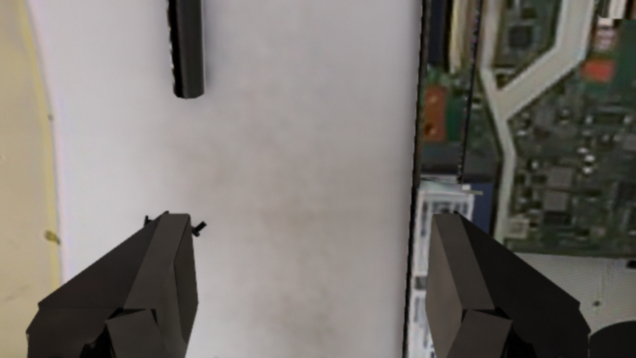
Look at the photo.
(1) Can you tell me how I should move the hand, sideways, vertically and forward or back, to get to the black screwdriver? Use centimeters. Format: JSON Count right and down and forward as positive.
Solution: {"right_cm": -3.4, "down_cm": -3.1, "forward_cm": 4.6}
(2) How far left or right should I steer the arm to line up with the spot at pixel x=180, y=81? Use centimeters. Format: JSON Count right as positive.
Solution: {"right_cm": -3.8}
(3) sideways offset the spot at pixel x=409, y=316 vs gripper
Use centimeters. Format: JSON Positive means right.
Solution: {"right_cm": 3.1}
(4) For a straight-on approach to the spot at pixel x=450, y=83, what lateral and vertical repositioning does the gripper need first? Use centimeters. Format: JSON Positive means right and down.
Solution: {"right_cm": 3.7, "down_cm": -3.2}
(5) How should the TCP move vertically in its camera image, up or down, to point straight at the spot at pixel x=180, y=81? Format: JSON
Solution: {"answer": "up"}
